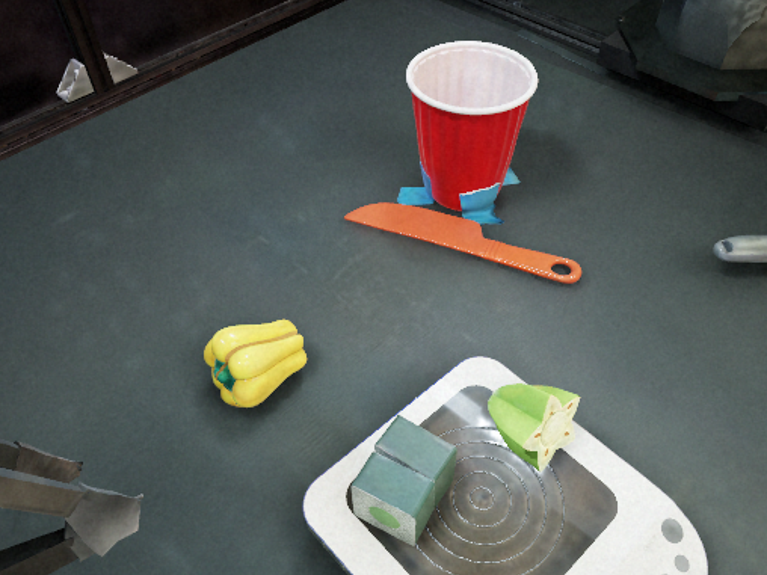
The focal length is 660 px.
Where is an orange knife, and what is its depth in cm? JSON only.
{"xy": [532, 263], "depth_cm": 51.8}
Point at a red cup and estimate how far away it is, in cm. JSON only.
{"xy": [464, 100], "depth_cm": 56.5}
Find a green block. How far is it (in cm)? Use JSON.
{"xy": [418, 447], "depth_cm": 33.9}
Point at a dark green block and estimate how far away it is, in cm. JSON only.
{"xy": [396, 504], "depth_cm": 31.9}
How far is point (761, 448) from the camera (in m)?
0.421
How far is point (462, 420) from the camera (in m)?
0.392
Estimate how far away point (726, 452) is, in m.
0.419
